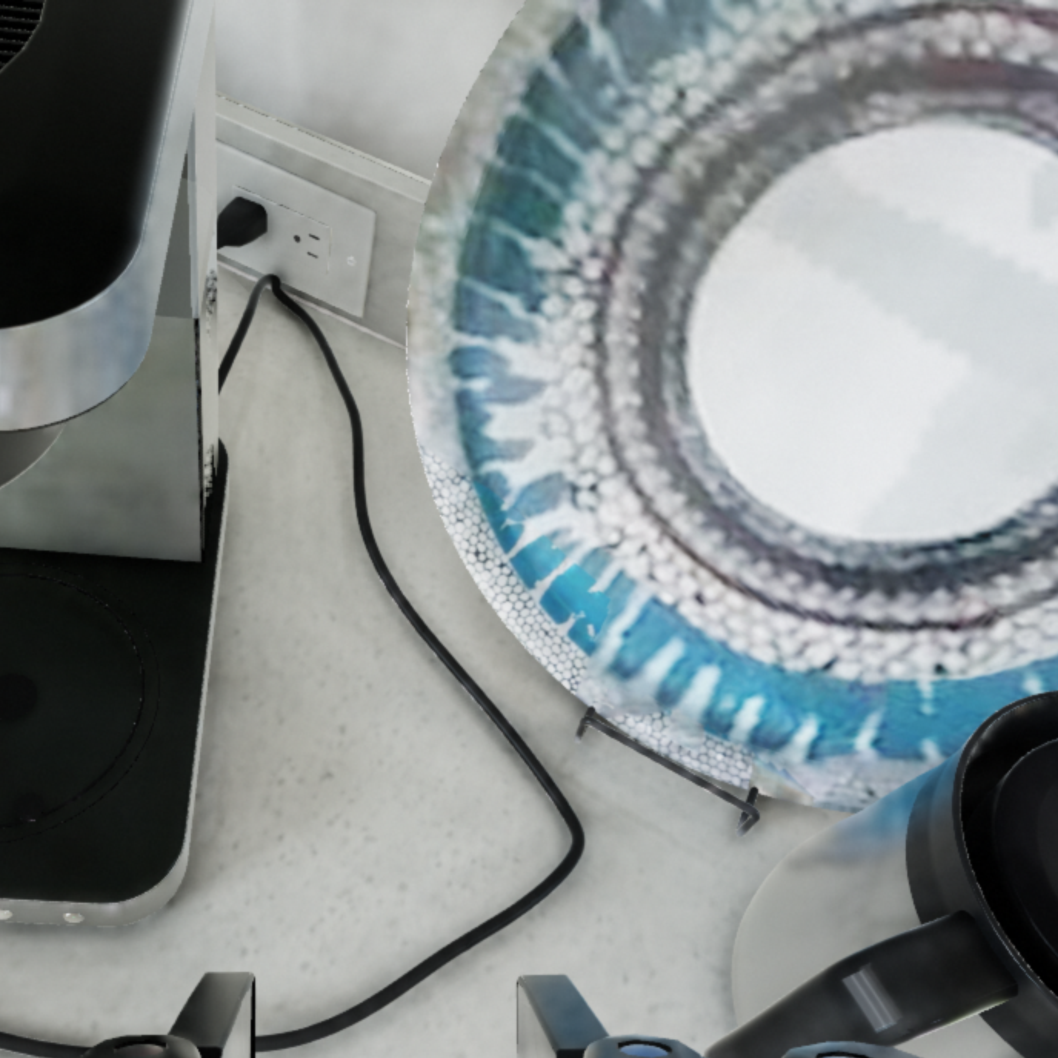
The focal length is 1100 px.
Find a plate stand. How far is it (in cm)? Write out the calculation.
Pixel: (751, 817)
Endpoints: (583, 716), (759, 818)
Size in pixels = sqrt((759 - 583)**2 + (818 - 716)**2) = 203 px
True size ~ 9.0 cm
Distance from the camera = focal length * true size / size in pixels = 1100 * 9.0 / 203 = 48.8 cm
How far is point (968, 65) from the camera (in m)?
0.418
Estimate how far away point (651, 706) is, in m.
0.543
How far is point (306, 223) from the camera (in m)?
0.659
